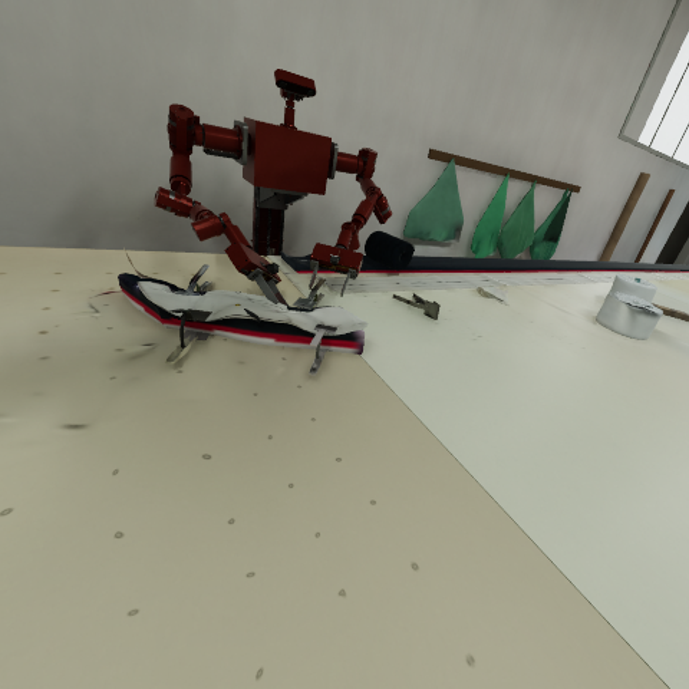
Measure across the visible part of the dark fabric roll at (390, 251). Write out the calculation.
Physical size ≈ 20.1 cm
Opposite edges: (366, 241), (410, 259)
Size in the image = √((410 − 366)² + (259 − 241)²) = 48 px
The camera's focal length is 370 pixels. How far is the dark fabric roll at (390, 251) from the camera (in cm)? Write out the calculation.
Distance = focal length × physical size ÷ size in the image = 370 × 20.1 ÷ 48 = 154.9 cm
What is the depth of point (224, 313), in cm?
85.6
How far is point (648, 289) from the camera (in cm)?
174.7
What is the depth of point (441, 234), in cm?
278.6
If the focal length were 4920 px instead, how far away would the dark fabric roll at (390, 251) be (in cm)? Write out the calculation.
Distance = focal length × physical size ÷ size in the image = 4920 × 20.1 ÷ 48 = 2060.2 cm
